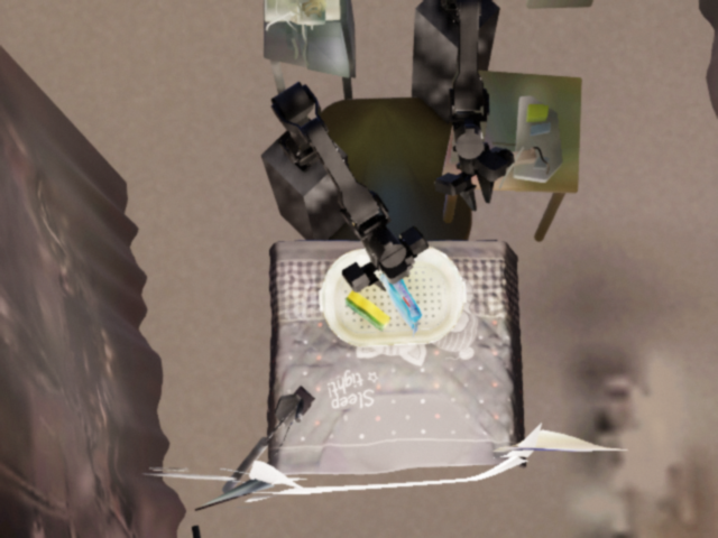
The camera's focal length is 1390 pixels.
1. Depth to the yellow sponge at (371, 316), please.
3.01 metres
2. Guess how far the blue package at (395, 290) is from the lens.
3.01 metres
3. How far away from the viewer does the spot at pixel (319, 350) sit?
3.07 metres
4. Guess how far the spot at pixel (498, 332) is from the lens.
3.07 metres
5. Identify whichever of the spot at pixel (339, 215) and the spot at pixel (360, 381) lies farther from the camera.
the spot at pixel (339, 215)
6. what's the real distance the blue package at (395, 290) to the yellow sponge at (371, 316)
0.08 metres
7. Give the depth of the spot at pixel (497, 254) relative to the camera.
3.11 metres
